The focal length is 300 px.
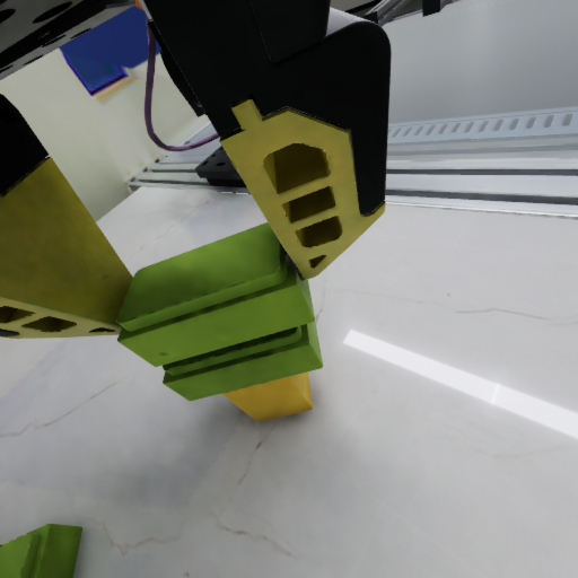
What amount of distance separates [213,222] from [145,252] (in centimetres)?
8.7

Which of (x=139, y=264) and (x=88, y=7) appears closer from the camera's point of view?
(x=88, y=7)

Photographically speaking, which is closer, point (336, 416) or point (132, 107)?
point (336, 416)

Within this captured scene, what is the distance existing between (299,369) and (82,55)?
0.586 metres

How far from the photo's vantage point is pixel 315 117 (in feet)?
0.146

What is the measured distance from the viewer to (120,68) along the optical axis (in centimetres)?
47.9

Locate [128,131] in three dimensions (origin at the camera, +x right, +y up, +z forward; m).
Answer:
(-0.277, 0.271, 0.509)

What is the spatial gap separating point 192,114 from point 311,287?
0.553m

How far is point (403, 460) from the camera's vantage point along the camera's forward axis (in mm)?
124

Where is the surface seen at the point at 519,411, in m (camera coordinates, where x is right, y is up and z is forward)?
(0.095, -0.050, 0.121)

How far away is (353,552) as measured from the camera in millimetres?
111

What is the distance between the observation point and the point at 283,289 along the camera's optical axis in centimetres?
8.6

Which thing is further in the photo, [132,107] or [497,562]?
[132,107]

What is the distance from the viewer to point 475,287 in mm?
164

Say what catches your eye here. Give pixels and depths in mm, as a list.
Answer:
- orange toy brick (271, 403): 142 mm
- long green toy brick (250, 306): 90 mm

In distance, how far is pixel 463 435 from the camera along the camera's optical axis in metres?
0.123

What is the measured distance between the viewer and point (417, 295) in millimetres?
174

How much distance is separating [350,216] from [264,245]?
3.4 cm
